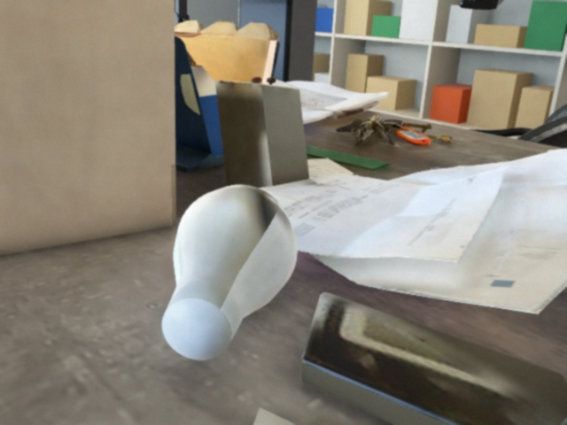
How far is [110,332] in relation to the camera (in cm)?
24.1

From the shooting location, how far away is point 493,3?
0.72m

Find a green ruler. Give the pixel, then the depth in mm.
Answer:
(324, 154), 553 mm

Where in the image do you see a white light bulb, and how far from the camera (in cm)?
(239, 228), 22.7 cm

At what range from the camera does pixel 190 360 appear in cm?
22.5

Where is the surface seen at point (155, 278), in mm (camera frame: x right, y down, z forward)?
(-68, 35, 291)

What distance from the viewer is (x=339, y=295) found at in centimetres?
28.3

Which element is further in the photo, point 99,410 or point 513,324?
point 513,324

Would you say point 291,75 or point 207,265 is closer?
point 207,265

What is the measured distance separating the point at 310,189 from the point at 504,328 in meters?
0.17

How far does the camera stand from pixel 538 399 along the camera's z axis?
191mm

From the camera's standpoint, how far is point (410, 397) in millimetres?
188

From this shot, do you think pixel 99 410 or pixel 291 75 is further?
pixel 291 75

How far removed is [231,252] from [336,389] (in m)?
0.07

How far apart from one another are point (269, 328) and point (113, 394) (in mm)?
76

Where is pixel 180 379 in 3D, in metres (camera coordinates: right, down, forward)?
(-0.040, 0.065, 0.213)

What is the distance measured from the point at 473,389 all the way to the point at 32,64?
10.24 inches

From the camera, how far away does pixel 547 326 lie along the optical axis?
0.866ft

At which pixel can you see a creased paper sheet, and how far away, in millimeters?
(412, 230), 291 millimeters

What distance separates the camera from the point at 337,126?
2.341 feet
